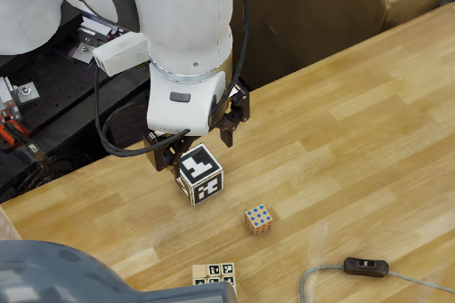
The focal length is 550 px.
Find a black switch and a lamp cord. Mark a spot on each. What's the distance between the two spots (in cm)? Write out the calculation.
Black switch: pixel (380, 273), depth ~ 75.7 cm
Lamp cord: pixel (301, 287), depth ~ 75.6 cm
Gap across the image ~ 11.0 cm
Depth gap = 75.7 - 75.6 = 0.1 cm
Straight-line distance = sqrt(gap across the image**2 + depth gap**2) = sqrt(11.0**2 + 0.1**2) = 11.0 cm
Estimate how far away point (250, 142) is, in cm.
87.7
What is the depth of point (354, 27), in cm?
105.3
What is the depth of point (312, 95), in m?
0.912
